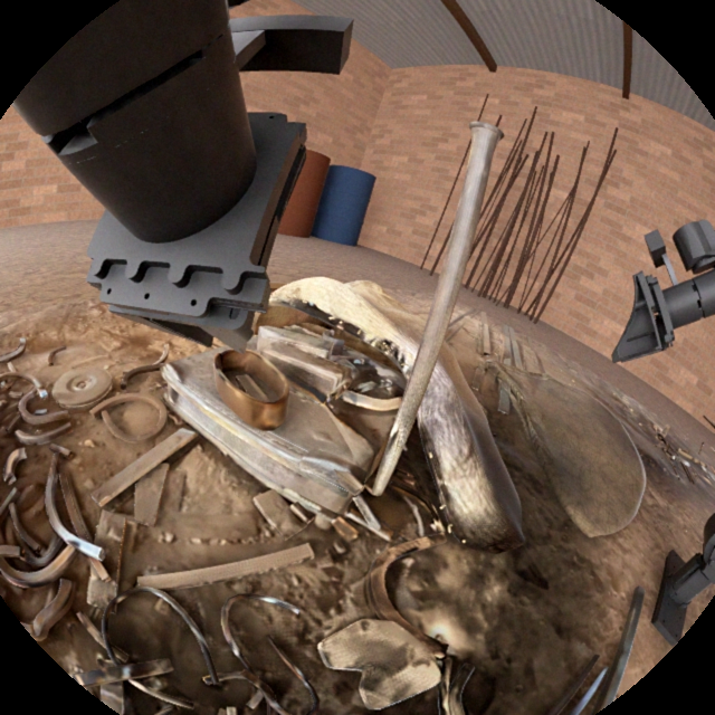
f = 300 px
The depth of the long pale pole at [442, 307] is 205 millimeters.
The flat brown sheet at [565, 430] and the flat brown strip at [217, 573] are 645 millimeters apart.
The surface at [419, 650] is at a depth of 135 millimeters.
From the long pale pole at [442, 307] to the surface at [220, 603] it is 278 millimeters.
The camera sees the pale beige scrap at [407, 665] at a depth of 122 millimeters.
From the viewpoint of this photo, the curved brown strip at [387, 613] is 166 millimeters away.
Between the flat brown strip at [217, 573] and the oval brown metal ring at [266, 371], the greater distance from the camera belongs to the oval brown metal ring.
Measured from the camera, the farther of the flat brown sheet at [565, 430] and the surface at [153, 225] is the flat brown sheet at [565, 430].
